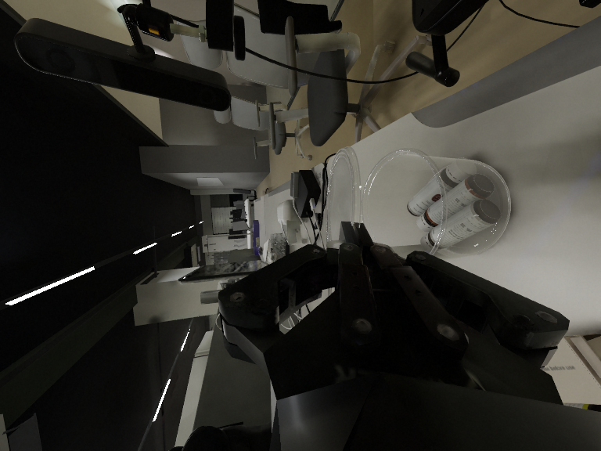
the black rectangular box at x=305, y=178 range from camera: 0.669 metres
farther object (the surface at x=555, y=8 | the surface at x=242, y=337): the surface at x=555, y=8
the surface at x=307, y=222 vs the surface at x=437, y=211 nearer: the surface at x=437, y=211
estimated depth of the surface at x=388, y=6: 1.400 metres
spatial distance the black rectangular box at x=305, y=178 to the surface at x=307, y=222: 0.175 metres
farther from lens, the surface at x=527, y=304 or the surface at x=408, y=448: the surface at x=527, y=304
